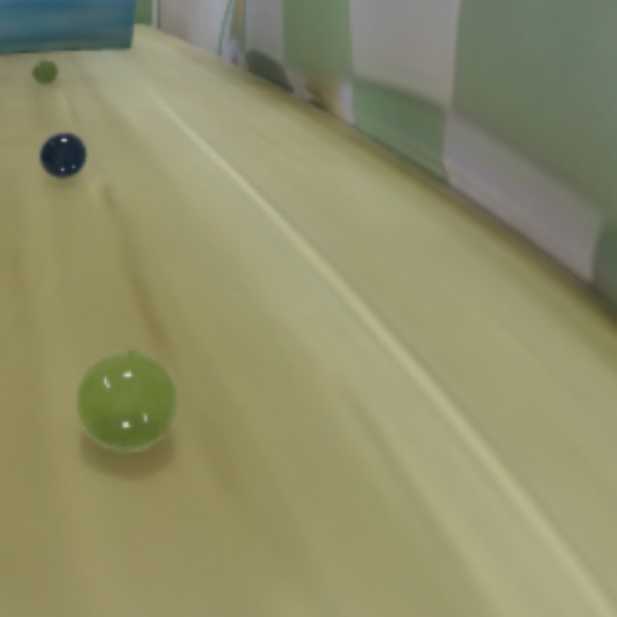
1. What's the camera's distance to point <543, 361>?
0.140 metres
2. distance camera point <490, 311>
0.157 metres
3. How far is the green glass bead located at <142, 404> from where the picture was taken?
0.077 metres
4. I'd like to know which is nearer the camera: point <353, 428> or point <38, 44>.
point <353, 428>
